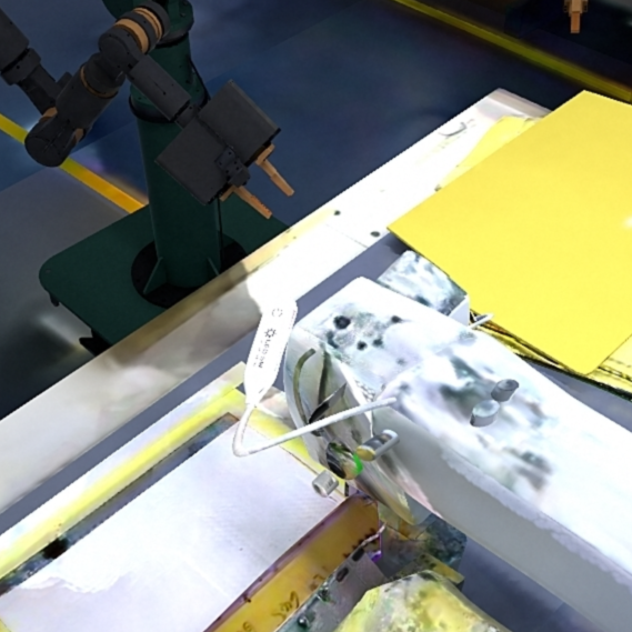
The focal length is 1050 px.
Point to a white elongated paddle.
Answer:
[270, 352]

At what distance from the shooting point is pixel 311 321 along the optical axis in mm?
916

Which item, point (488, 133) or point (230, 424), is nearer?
point (230, 424)

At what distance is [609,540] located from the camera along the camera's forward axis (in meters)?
0.746

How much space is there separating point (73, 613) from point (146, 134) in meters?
1.108

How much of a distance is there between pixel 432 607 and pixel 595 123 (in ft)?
3.102

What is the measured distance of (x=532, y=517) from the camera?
0.785 metres

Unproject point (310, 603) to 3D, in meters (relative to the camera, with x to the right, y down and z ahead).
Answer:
(-0.005, 0.271, 0.989)

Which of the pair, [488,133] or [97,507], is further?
[488,133]

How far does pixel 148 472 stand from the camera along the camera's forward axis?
1.158m

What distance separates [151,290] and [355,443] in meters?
1.318

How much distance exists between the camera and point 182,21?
5.893ft

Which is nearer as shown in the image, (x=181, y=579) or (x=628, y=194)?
(x=181, y=579)

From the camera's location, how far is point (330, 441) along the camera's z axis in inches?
37.98

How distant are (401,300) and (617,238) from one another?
56.4 centimetres

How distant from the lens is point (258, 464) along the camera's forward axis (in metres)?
1.162

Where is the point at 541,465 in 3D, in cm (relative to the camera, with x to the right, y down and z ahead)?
(17.0, 11.3, 79.3)

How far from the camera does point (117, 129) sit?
308.4 centimetres
